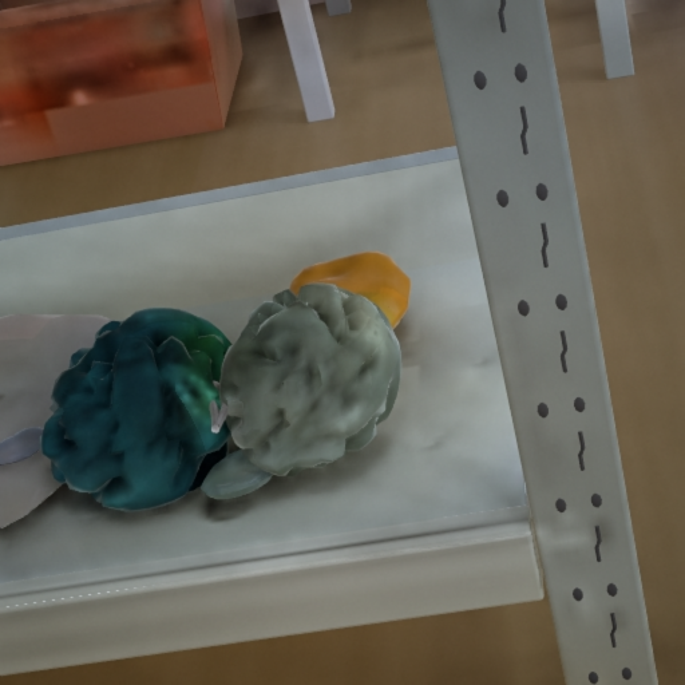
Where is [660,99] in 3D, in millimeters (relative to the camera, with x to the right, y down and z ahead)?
(467, -357, 2533)

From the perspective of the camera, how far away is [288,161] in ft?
8.643

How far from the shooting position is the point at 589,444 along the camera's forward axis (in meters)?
0.864

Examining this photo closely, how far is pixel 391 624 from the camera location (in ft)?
5.421

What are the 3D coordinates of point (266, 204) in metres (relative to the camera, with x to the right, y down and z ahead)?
(-0.057, -0.105, 1.310)

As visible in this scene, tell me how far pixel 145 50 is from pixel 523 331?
6.544 ft

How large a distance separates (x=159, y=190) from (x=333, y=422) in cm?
175.1

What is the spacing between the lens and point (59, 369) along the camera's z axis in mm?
1127

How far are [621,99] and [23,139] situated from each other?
38.60 inches

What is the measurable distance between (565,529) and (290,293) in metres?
0.211

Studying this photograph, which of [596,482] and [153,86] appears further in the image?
[153,86]

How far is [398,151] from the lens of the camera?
101.43 inches

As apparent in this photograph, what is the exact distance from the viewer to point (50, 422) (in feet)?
3.263

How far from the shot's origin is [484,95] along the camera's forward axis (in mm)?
769

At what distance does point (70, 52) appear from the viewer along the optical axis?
274.5 centimetres

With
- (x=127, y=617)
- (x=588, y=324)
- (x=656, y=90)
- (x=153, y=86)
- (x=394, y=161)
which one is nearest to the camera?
(x=588, y=324)

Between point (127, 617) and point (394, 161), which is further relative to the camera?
point (394, 161)
